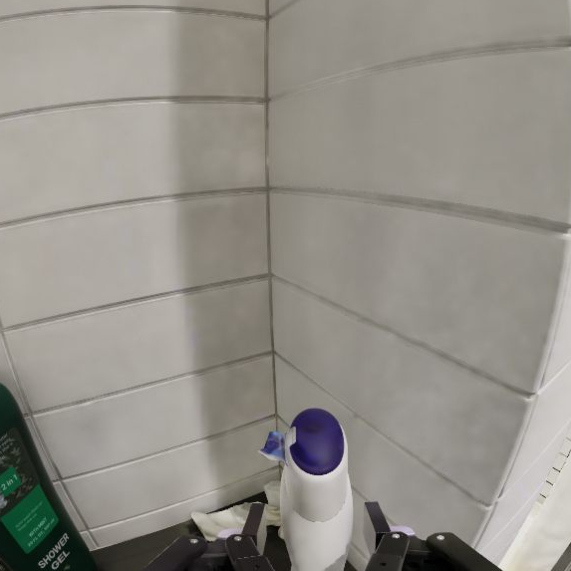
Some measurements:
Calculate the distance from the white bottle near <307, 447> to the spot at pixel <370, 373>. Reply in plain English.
The direct distance between the white bottle near <307, 447> and the spot at pixel <370, 373> works out to 86 millimeters.
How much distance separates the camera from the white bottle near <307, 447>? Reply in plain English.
Relative to the camera, the white bottle near <307, 447> sits at a depth of 165 millimeters.
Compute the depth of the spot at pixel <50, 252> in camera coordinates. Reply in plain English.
Looking through the camera, the spot at pixel <50, 252> is about 237 millimeters away.
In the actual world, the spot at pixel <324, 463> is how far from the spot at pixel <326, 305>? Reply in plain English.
A string stretched from the spot at pixel <324, 463> to the spot at pixel <326, 305> would measure 129 millimeters.
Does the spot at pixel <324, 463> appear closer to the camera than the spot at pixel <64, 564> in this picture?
yes
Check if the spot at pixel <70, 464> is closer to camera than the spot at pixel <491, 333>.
no
